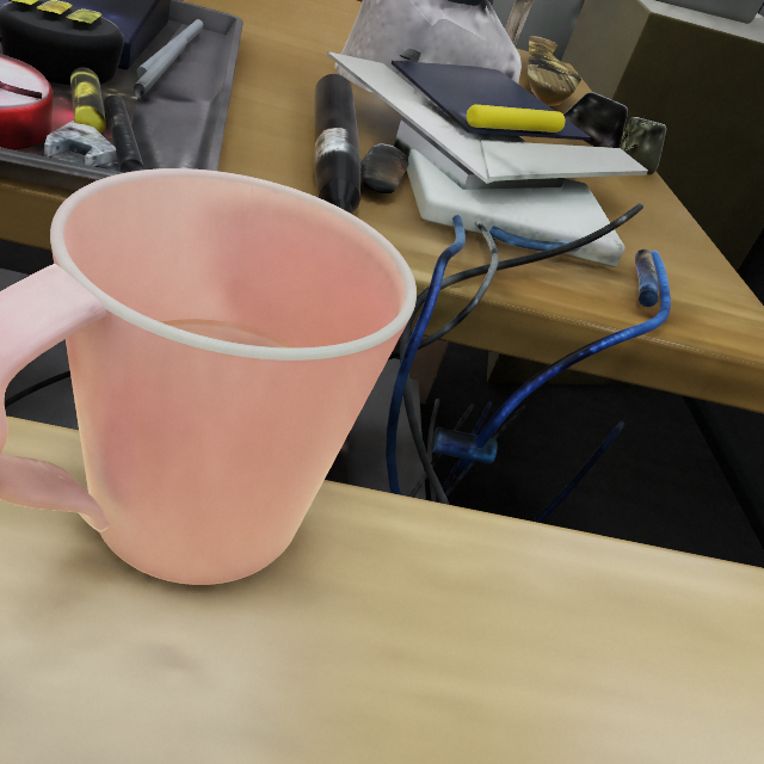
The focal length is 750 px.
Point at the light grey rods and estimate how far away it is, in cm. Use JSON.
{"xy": [153, 73], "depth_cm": 60.0}
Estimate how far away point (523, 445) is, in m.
1.497
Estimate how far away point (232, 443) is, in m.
0.121
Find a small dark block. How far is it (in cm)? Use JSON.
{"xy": [386, 177], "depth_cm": 56.5}
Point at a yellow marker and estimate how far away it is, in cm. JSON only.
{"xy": [548, 118], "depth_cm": 63.5}
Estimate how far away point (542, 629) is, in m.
0.169
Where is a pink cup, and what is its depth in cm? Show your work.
Pixel: (145, 279)
Edges: (91, 527), (267, 181)
Size in pixels = sqrt((267 - 91)^2 + (527 - 181)^2) = 388 px
Real size ≈ 7.6 cm
Distance = focal length * real size / size in pixels = 750 * 7.6 / 388 = 14.7 cm
